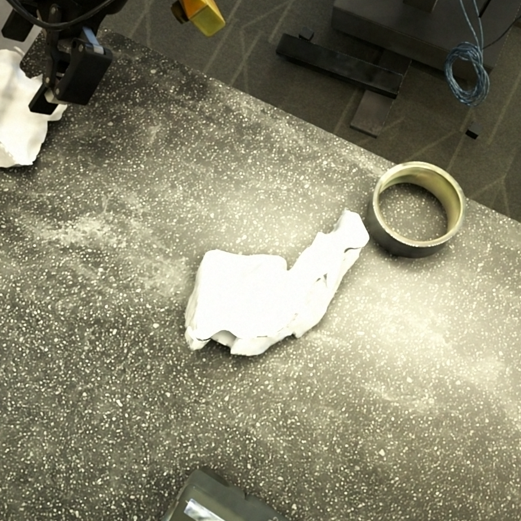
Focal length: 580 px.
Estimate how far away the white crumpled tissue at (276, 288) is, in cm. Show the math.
Actual size ≈ 16.0 cm
Edge pixels: (185, 318), (352, 265)
Apparent size = √((352 − 185)² + (318 − 265)²) = 175 px
Distance = focal length × actual size ÷ apparent size = 580 × 16.0 ÷ 175 = 53.0 cm
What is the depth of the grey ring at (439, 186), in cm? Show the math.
Actual size ≈ 9.3 cm
Edge pixels: (382, 246), (447, 173)
Apparent size = √((447 − 382)² + (246 − 173)²) = 98 px
Distance = focal length × actual size ÷ apparent size = 580 × 9.3 ÷ 98 = 55.0 cm
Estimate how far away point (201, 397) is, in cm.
55.2
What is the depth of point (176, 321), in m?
0.566
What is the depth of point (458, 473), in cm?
54.3
